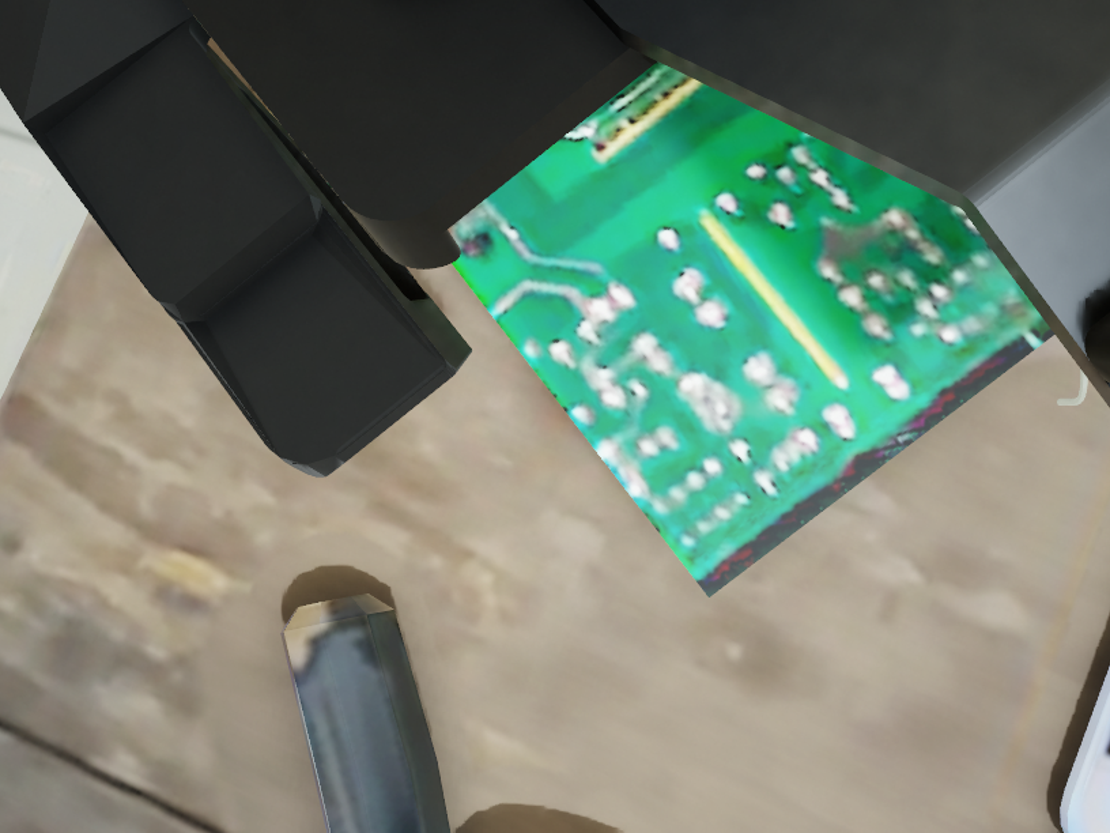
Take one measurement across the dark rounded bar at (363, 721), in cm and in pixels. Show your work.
Physical size ≈ 2.0 cm
Edges: (304, 735), (422, 708)
Size in pixels = √((422 − 304)² + (735 − 708)²) = 121 px
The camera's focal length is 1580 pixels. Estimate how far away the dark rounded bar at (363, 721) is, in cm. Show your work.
Distance = focal length × physical size ÷ size in pixels = 1580 × 2.0 ÷ 121 = 26.1 cm
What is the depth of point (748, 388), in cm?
22.8
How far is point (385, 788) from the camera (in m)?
0.247
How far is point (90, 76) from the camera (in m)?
0.171
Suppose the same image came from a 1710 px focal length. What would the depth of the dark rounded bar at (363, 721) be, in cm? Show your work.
Distance = focal length × physical size ÷ size in pixels = 1710 × 2.0 ÷ 121 = 28.3 cm
